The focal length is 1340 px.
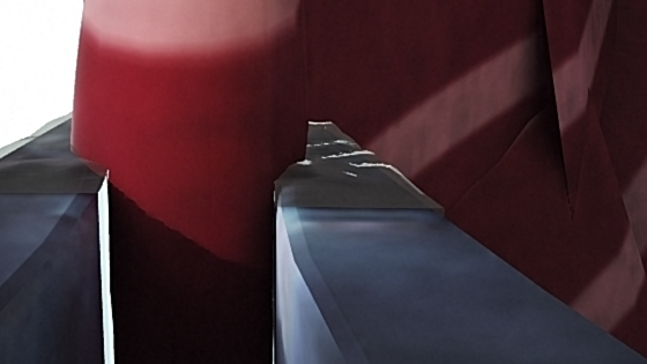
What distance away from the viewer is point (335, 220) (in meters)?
0.07

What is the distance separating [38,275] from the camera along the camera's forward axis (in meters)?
0.06

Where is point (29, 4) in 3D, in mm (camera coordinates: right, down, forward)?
(-101, -61, 457)

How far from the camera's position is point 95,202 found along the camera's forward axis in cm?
6.7

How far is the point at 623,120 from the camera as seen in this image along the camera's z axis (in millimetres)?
177

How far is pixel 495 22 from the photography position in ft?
0.43

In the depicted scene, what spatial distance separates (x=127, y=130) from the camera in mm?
69

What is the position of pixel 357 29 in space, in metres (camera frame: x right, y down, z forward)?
(0.003, -0.012, 0.104)

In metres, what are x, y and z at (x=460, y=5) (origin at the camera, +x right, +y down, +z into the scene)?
(0.013, -0.016, 0.123)

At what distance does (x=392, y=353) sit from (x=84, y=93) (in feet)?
0.10

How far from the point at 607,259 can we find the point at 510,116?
2.3 cm

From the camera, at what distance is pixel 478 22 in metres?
0.13

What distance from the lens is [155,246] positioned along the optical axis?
0.07m

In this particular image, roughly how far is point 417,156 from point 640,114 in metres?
0.07

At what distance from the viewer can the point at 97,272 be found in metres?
0.07

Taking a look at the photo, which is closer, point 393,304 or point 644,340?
point 393,304

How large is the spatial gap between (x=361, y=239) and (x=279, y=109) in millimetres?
12

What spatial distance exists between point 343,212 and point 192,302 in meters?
0.01
